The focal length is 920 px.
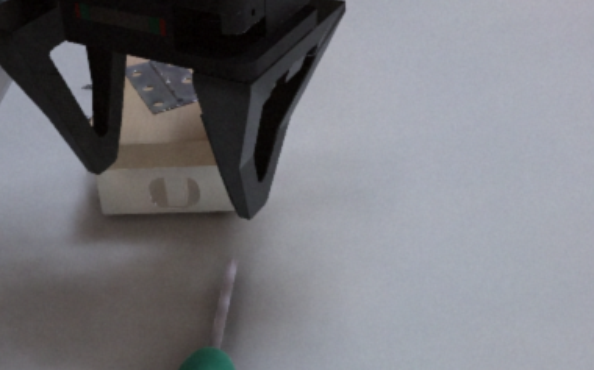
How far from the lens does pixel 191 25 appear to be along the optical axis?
0.278 meters

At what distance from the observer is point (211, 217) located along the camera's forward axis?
1.619 feet

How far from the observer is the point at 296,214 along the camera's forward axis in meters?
0.493

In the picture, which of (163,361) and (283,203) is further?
(283,203)

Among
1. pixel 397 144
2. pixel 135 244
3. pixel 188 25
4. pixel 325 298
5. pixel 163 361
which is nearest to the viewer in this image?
pixel 188 25

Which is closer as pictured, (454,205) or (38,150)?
(454,205)

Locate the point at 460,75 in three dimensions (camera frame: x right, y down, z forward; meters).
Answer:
(0.107, -0.072, 0.610)

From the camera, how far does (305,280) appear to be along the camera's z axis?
0.449 m

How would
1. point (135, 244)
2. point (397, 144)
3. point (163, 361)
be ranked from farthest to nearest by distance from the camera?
point (397, 144) > point (135, 244) > point (163, 361)

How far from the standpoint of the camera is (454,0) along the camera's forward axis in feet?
2.325

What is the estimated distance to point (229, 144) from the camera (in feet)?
0.972

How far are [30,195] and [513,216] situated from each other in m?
0.266

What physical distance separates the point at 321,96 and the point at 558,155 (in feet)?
0.506

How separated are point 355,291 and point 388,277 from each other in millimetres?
19

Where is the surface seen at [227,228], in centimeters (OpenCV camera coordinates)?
(-3.7, 2.3, 48.5)

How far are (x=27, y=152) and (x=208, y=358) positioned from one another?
0.243m

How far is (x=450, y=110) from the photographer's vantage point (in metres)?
0.575

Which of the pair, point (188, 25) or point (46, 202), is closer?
point (188, 25)

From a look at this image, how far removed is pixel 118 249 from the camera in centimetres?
47.5

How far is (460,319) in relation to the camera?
42.2 cm

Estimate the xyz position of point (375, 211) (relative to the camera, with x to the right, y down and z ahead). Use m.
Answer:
(0.042, 0.014, 0.492)

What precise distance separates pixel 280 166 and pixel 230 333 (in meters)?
0.138
